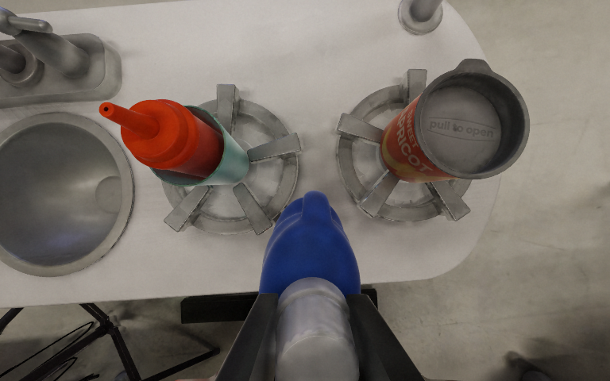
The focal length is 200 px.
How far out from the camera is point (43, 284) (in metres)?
0.196

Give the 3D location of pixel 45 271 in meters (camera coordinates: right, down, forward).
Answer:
(-0.255, 0.080, 0.193)

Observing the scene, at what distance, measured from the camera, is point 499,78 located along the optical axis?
114 mm

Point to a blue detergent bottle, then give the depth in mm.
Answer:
[305, 229], 76 mm

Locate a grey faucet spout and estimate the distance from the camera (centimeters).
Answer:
(6,60), 17.1 centimeters

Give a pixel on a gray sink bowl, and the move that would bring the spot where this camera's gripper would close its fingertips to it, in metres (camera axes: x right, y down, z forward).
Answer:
[44, 231], offset (-0.301, 0.004, 0.163)

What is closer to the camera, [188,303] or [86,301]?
[86,301]

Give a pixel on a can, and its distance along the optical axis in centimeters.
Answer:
(415,164), 13.1 centimeters

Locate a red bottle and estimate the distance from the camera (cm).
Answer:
(160, 144), 8.9 cm

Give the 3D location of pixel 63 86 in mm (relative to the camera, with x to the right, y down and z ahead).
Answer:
(-229, -98, 186)

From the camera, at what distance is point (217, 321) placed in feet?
1.971

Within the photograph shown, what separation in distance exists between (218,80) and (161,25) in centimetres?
8.4

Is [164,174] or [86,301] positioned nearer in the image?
[164,174]

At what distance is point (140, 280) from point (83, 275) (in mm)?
58

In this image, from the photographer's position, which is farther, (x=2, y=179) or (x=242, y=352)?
(x=2, y=179)

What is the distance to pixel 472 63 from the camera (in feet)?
0.376

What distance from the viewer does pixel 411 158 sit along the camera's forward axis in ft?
0.427

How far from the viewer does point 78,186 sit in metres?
0.252

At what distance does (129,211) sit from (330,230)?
0.218m

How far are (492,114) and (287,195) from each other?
157 mm

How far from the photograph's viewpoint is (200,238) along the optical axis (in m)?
0.196

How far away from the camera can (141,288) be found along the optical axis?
0.639ft
